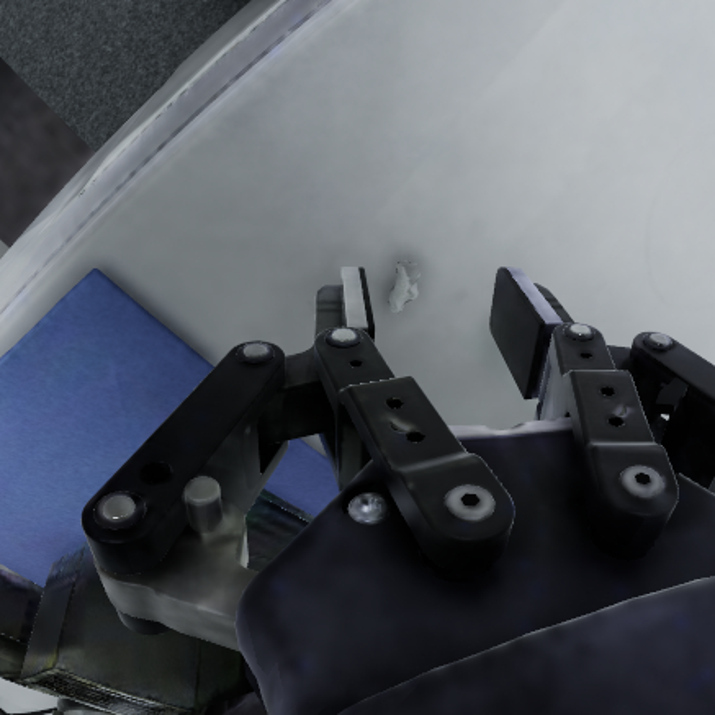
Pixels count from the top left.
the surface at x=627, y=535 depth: 3 inches.
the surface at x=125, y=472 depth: 3 inches.
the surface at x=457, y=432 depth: 4 inches.
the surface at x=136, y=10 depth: 34 inches.
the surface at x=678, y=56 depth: 7 inches.
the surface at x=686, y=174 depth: 8 inches.
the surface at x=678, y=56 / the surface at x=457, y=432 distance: 7 inches.
